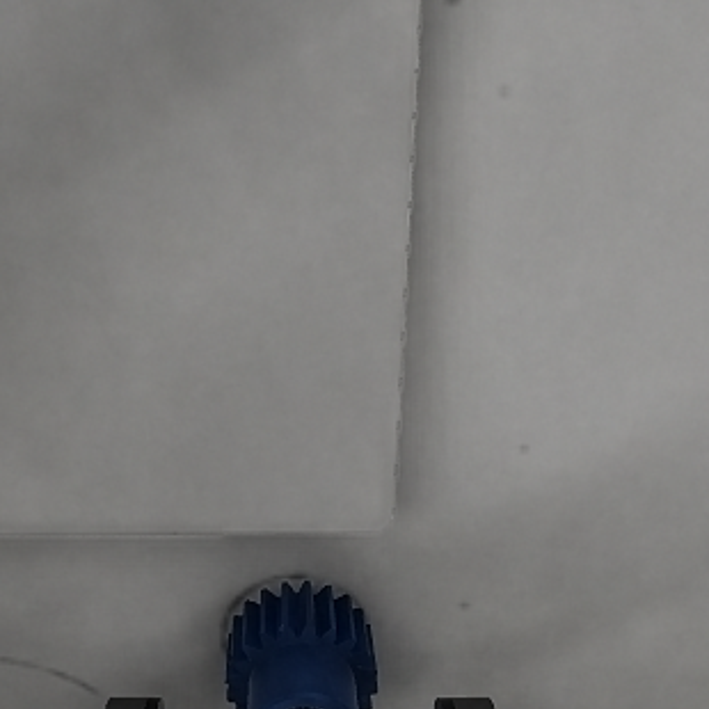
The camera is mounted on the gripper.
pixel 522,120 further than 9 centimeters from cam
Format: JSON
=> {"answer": true}
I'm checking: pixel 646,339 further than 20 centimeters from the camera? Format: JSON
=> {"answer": false}
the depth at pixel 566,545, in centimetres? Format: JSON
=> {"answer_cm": 14.4}
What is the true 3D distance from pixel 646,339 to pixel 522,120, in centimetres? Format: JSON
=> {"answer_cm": 3.5}
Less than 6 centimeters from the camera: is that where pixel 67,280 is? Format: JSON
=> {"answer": false}
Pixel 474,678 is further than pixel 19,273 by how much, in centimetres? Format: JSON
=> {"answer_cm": 4.5}
